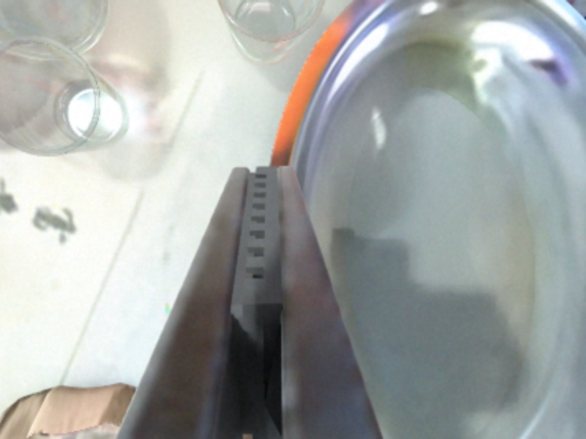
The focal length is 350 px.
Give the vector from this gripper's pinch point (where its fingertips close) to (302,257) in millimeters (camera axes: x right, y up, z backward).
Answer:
(7, -4, 32)

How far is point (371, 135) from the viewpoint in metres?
0.217

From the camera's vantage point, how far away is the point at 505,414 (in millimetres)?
262

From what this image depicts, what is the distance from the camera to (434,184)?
0.744ft

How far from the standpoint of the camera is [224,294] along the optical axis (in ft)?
0.117

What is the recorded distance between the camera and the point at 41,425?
0.641ft

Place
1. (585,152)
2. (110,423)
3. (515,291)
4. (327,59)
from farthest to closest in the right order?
(515,291), (585,152), (110,423), (327,59)

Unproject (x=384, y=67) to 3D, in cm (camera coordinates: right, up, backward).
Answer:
(5.5, 9.1, -21.1)

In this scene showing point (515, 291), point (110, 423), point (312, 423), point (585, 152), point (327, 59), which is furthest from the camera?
point (515, 291)

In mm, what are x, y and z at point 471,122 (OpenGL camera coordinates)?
(112, 61, -223)

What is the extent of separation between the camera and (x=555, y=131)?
8.79 inches

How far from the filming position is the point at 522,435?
26.4cm

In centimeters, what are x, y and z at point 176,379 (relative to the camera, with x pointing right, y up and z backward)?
(-0.9, -1.2, -2.7)

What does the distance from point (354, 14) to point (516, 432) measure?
30.7 centimetres

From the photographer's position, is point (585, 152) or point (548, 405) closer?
point (585, 152)

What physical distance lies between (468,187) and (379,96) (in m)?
0.083

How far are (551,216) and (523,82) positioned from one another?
9.0 cm

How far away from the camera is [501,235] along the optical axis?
238 millimetres

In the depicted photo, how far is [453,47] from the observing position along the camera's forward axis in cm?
21.2

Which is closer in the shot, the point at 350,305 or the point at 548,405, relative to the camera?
the point at 350,305

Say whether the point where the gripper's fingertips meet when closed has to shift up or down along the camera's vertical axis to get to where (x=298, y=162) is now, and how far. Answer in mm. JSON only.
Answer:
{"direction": "up", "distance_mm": 32}

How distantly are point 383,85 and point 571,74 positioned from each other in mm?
102

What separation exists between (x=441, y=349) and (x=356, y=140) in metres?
0.156

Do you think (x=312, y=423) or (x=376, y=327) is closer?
(x=312, y=423)

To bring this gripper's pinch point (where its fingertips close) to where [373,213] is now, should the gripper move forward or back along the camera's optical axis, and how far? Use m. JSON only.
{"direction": "forward", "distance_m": 0.152}

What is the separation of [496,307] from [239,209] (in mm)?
253

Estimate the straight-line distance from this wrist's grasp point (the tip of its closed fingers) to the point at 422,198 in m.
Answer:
0.178
